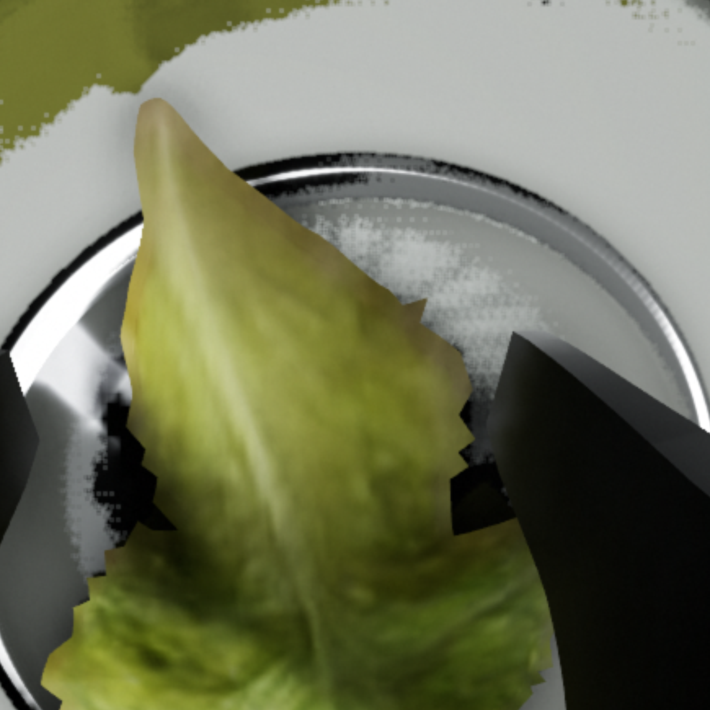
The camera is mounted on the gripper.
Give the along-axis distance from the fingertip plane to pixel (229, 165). 1.5 inches
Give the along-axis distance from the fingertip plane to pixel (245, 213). 0.4 inches
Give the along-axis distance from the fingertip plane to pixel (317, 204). 1.6 inches
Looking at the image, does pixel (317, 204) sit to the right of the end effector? Yep
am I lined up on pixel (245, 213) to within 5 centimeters Yep
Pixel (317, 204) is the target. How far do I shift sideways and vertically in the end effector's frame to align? 0.5 inches right and 0.8 inches up
